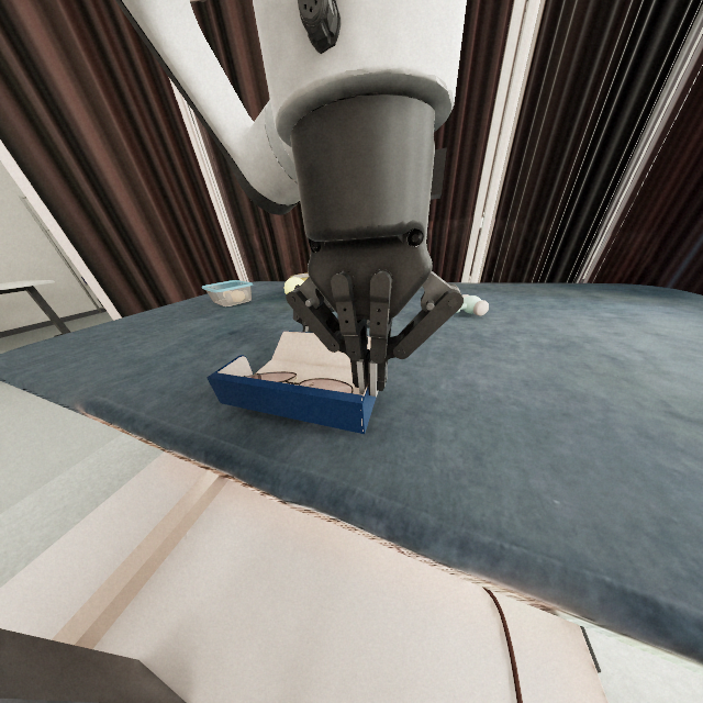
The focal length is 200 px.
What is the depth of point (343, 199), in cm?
9.3
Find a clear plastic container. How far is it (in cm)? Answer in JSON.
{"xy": [218, 297], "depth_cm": 65.3}
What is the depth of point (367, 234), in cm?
10.0
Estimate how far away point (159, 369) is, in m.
0.34
